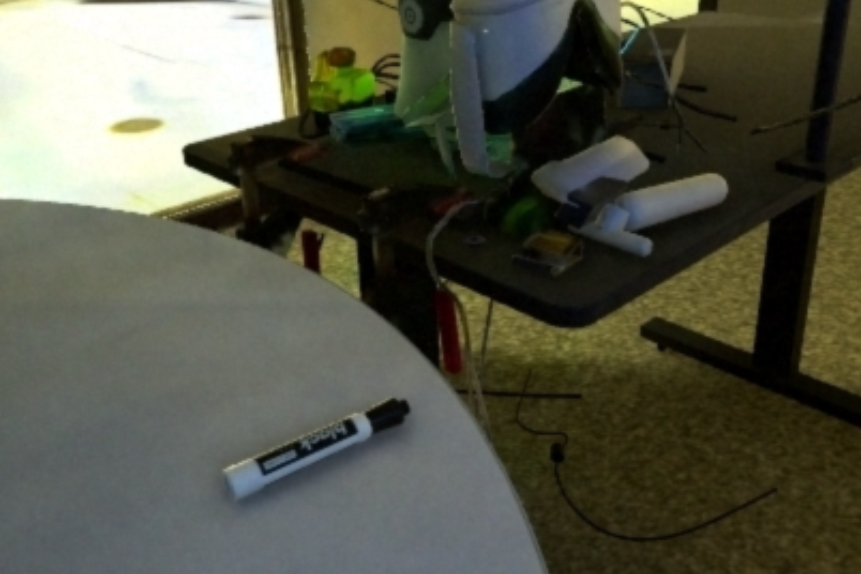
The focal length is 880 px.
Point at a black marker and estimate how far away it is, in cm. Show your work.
Position in the image: (315, 450)
Edge pixels: (225, 487), (367, 420)
Apparent size = sqrt((367 - 225)**2 + (487 - 420)**2) = 157 px
Physical size ~ 9.2 cm
Distance from the camera = focal length * physical size / apparent size = 880 * 9.2 / 157 = 51.6 cm
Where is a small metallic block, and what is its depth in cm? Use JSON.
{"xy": [540, 255], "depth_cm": 72.5}
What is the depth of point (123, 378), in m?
0.625
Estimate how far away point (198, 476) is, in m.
0.523
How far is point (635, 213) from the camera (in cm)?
75.2
